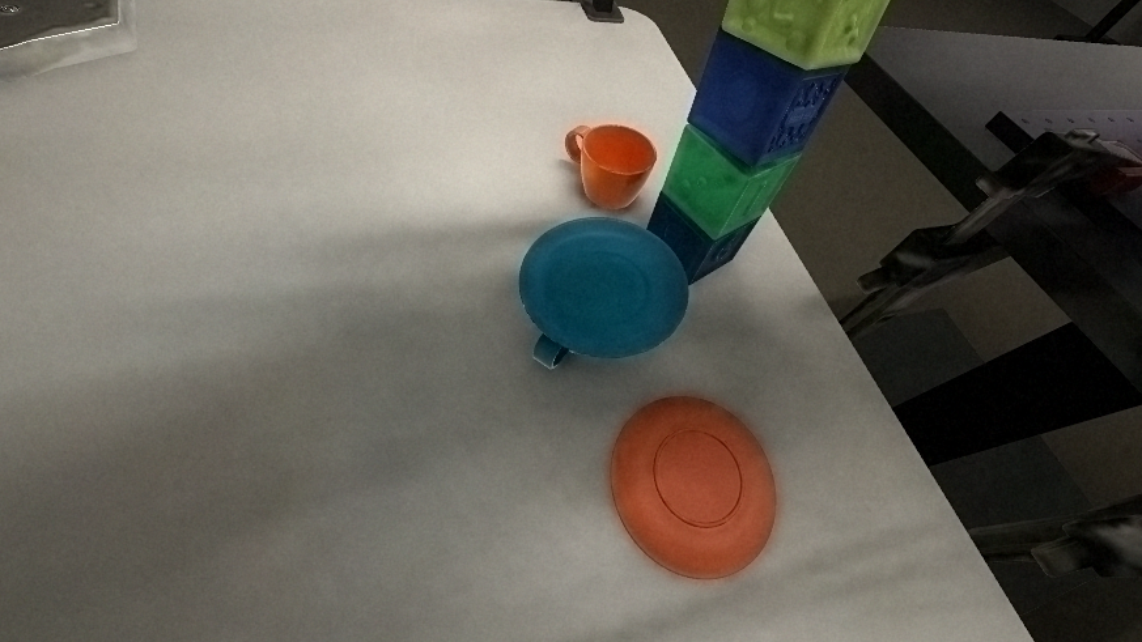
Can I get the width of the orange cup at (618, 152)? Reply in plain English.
Best guess: 2.4 in.
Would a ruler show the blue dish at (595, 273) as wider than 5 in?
No.
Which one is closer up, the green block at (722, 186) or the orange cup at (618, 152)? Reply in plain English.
The green block is nearer.
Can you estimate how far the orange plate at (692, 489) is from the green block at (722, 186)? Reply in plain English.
approx 6.9 in
